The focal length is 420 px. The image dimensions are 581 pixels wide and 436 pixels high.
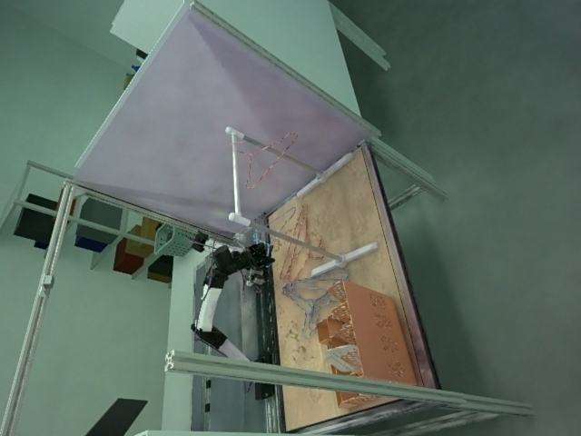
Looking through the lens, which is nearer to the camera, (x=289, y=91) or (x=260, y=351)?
(x=289, y=91)

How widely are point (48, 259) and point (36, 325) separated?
0.943 ft

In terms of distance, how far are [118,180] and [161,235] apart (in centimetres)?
113.0

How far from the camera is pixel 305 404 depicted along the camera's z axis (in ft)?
5.72

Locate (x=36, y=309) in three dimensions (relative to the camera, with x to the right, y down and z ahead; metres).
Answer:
(-1.005, 0.361, 1.669)

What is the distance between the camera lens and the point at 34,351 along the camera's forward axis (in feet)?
5.22

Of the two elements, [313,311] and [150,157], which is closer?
[313,311]

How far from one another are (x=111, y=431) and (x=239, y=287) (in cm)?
94.2

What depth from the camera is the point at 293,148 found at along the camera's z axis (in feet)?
6.71

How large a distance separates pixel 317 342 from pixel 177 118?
1.14 meters

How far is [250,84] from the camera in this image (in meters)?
1.72

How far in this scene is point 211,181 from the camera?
217.7cm

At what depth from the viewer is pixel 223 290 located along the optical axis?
2.50 metres

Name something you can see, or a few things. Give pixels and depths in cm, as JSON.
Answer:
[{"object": "orange file organizer", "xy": [375, 357], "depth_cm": 132.6}]

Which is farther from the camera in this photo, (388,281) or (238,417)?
(238,417)

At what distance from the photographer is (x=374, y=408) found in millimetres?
1509

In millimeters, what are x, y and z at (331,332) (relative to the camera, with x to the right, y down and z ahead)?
(162, 451, 1655)

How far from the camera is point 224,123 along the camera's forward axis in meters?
1.87
